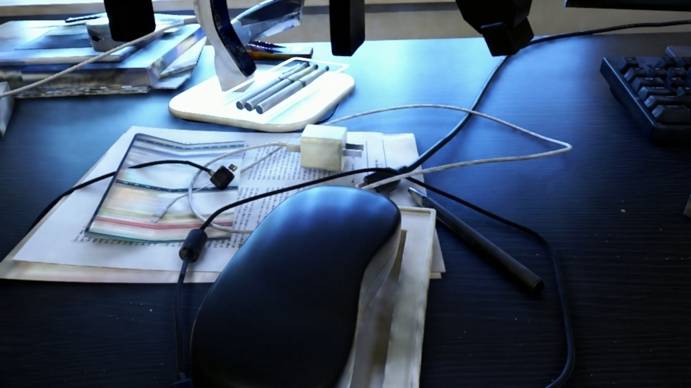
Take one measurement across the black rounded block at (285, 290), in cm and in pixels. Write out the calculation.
Actual size ~ 7.1 cm
Endpoints: (224, 268), (362, 318)
Size in the image = sqrt((362 - 224)**2 + (318 - 268)**2) = 147 px
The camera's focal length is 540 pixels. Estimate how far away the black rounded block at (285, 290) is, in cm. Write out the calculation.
Distance = focal length * actual size / size in the image = 540 * 7.1 / 147 = 26.1 cm
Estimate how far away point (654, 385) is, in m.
0.265
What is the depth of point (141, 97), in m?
0.639
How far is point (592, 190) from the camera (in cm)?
42.5
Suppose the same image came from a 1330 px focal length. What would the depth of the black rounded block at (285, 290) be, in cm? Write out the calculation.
Distance = focal length * actual size / size in the image = 1330 * 7.1 / 147 = 64.2 cm
